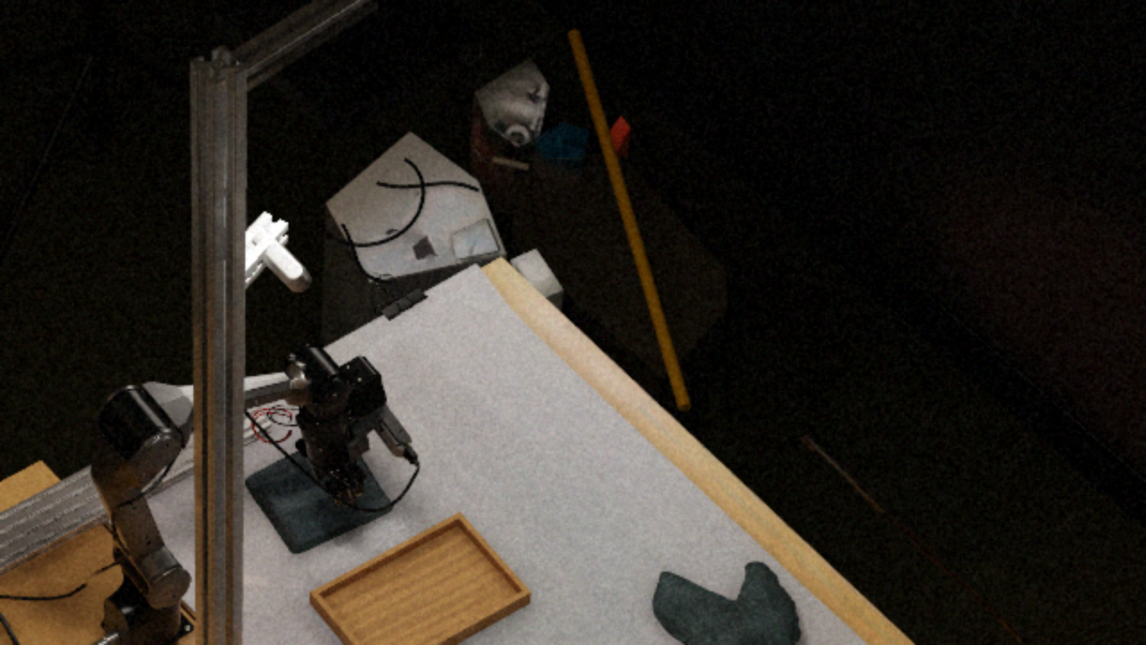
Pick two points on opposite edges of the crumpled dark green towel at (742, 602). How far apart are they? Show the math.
Real size ≈ 18.8 cm
Edges: (651, 602), (794, 602)
Size in pixels = 794 − 651 = 143 px
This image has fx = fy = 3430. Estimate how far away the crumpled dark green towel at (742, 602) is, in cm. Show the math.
Distance from the camera = focal length × real size / size in pixels = 3430 × 18.8 / 143 = 450.9 cm
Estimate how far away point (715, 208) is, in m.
6.026
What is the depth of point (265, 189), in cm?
597.5
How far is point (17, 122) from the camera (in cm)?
603.4
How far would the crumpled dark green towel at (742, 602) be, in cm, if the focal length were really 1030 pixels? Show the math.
Distance from the camera = focal length × real size / size in pixels = 1030 × 18.8 / 143 = 135.4 cm
